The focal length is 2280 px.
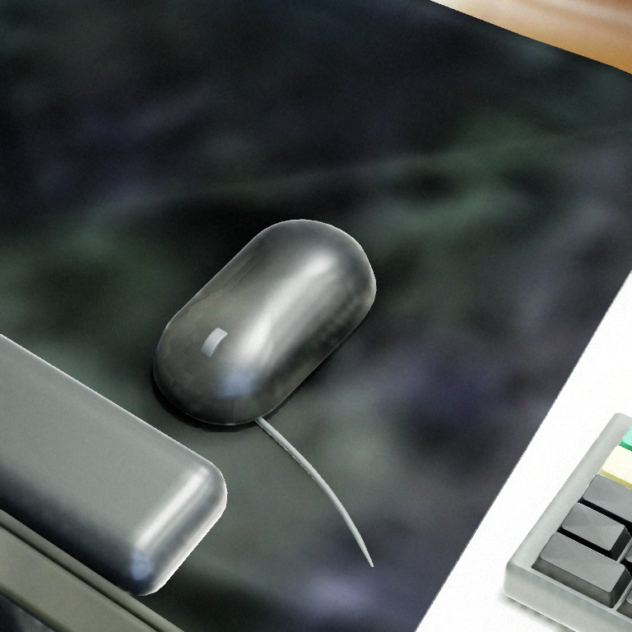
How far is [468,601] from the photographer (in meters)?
0.93

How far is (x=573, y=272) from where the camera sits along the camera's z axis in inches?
40.65

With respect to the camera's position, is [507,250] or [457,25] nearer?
[507,250]

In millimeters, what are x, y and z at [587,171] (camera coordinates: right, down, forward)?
(128, -68, 1071)

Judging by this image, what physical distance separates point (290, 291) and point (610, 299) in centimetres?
14.9

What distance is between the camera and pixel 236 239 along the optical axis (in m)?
1.04

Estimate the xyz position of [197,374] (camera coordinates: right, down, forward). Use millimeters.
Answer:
(-50, 25, 967)

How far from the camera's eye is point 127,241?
104.1cm

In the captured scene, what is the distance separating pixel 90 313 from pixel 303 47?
0.20m

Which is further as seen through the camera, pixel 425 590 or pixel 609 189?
pixel 609 189

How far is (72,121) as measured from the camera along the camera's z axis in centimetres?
109.0

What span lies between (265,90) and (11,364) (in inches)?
25.77

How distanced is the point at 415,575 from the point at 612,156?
0.25 meters

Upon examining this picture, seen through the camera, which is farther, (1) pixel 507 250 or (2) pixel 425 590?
(1) pixel 507 250

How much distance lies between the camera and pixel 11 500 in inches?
17.66

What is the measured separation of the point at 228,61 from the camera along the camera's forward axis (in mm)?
1117

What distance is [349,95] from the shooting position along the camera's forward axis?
3.618 feet
